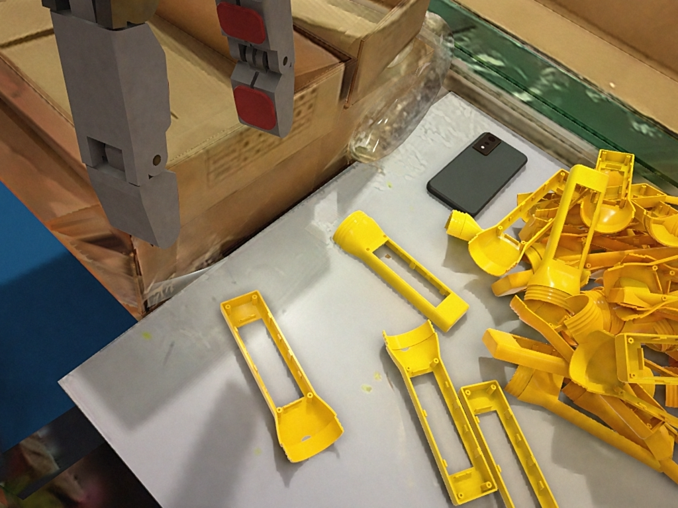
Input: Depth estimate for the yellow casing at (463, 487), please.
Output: 452 millimeters
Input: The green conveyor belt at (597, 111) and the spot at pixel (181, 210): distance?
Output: 608 millimeters
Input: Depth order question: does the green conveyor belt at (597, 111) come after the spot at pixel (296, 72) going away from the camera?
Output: Yes
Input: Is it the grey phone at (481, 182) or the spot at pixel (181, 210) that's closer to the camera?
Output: The spot at pixel (181, 210)
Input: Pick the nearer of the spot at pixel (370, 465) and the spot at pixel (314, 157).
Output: The spot at pixel (370, 465)
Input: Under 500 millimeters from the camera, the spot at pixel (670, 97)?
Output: No
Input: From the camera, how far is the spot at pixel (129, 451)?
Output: 426 millimeters
